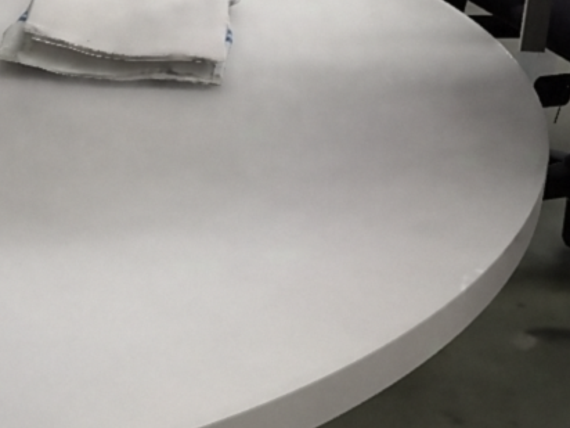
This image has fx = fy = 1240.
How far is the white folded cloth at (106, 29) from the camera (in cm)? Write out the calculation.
True size ≈ 15.0 cm
Edge pixels: (18, 20), (231, 43)
Apparent size = √((231 − 18)² + (43 − 20)²) = 214 px
Distance from the camera = focal length × true size / apparent size = 1240 × 15.0 / 214 = 86.9 cm
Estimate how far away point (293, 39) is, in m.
0.871
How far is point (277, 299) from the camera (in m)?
0.551
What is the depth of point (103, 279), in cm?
56.2
